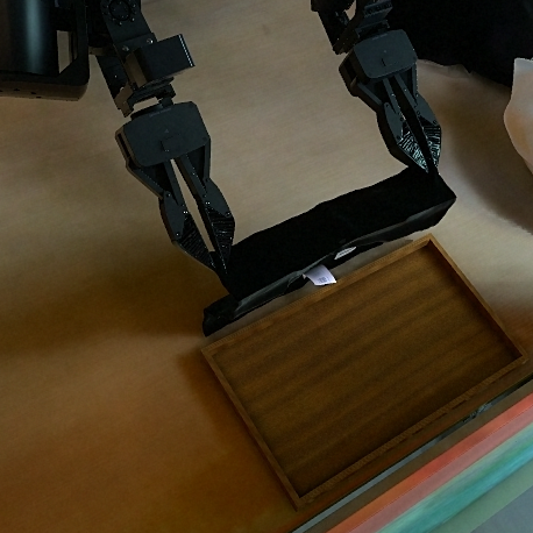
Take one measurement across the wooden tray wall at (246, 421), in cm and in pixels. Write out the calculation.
Actual size ≈ 23.9 cm
Endpoints: (202, 350), (300, 508)
Apparent size = √((300 − 202)² + (508 − 350)²) = 186 px
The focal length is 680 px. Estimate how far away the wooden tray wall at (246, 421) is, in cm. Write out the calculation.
Distance = focal length × actual size ÷ apparent size = 680 × 23.9 ÷ 186 = 87.4 cm
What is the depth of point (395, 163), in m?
1.123
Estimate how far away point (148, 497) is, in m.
0.816
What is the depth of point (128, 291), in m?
0.936
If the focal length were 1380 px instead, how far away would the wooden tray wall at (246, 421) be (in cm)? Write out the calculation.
Distance = focal length × actual size ÷ apparent size = 1380 × 23.9 ÷ 186 = 177.3 cm
